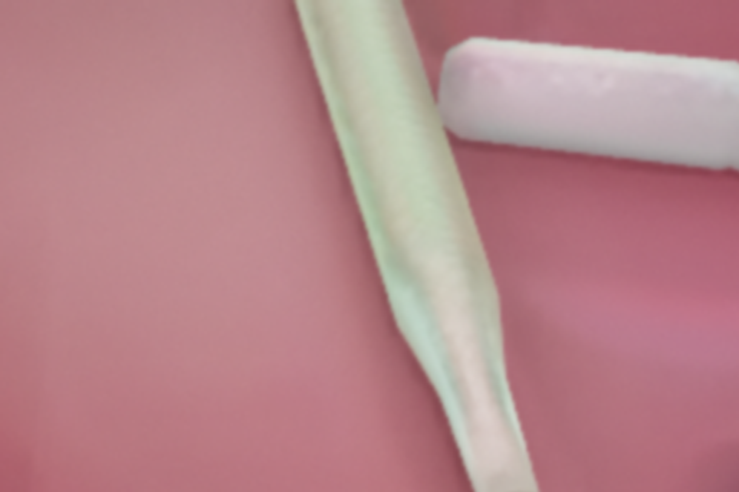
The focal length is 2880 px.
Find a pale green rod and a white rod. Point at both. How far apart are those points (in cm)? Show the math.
Pale green rod: at (363, 93), depth ≈ 31.0 cm
White rod: at (645, 96), depth ≈ 30.6 cm
Difference across the image ≈ 3.0 cm
Depth difference = 31.0 − 30.6 = 0.4 cm
Distance = √(difference across the image² + depth difference²) = √(3.0² + 0.4²) = 3.0 cm
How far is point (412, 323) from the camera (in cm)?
29.1
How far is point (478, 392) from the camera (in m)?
0.283
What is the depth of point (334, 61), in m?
0.315
